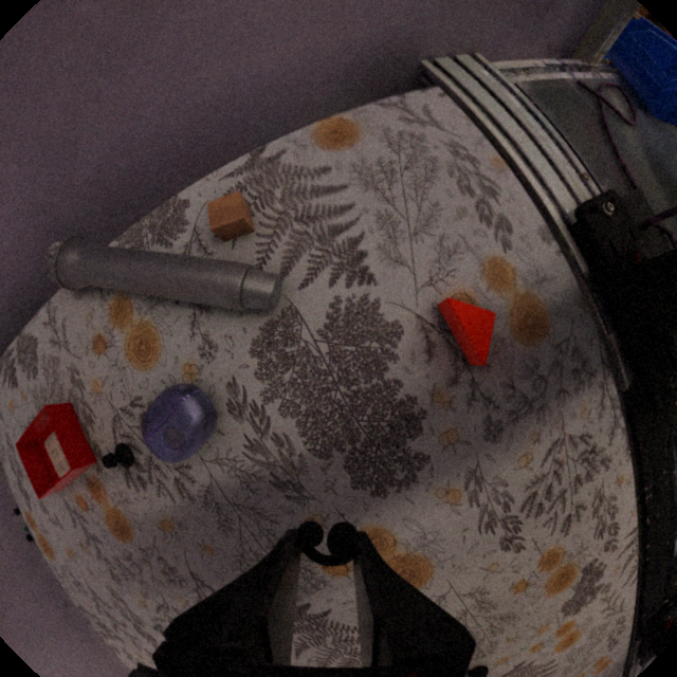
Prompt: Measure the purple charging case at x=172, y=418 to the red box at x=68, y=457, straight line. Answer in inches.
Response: Roughly 5.2 in in a straight line.

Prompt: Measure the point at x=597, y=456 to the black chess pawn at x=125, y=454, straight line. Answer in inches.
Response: Roughly 15.9 in in a straight line.

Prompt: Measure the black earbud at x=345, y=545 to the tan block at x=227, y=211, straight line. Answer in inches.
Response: Roughly 8.2 in in a straight line.

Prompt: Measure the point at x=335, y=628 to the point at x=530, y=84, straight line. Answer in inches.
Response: Roughly 23.0 in in a straight line.

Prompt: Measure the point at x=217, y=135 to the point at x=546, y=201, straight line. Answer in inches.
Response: Roughly 12.0 in in a straight line.

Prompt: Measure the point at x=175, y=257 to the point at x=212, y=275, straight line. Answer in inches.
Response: Roughly 1.4 in in a straight line.

